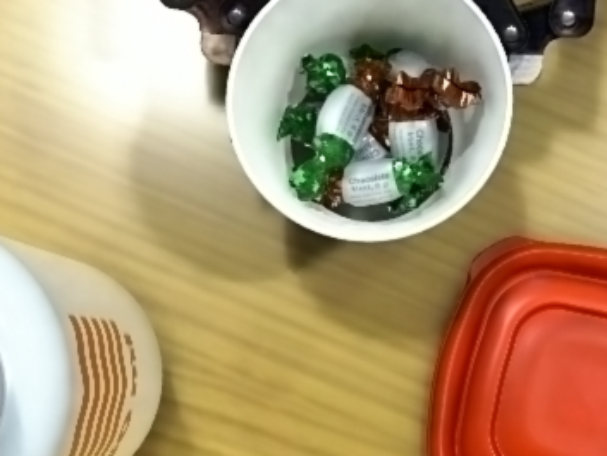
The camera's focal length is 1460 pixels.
Prompt: In this picture, how far from the camera is the wrapped mint at pixel (368, 176)? Tell me briefly.
Response: Around 49.9 cm.

Prompt: How far is the wrapped candy at pixel (344, 128) from where the picture was taken? Tell me briefly.
Response: I'd say 50.5 cm.

Prompt: Can you measure the wrapped candy at pixel (344, 128) to the wrapped mint at pixel (368, 176)? Tell me briefly.
Response: That's roughly 1.9 cm.

Prompt: Where along the depth axis is the point at (88, 35), counting from the camera? Tell me briefly.
Response: I'd estimate 56.9 cm.

Prompt: Kindly provide the distance between the point at (279, 384) and the point at (337, 150). Tell me briefly.
Response: They're about 10.3 cm apart.

Prompt: The point at (470, 431) is how far from the point at (71, 4)? Tell me briefly.
Response: Approximately 22.5 cm.

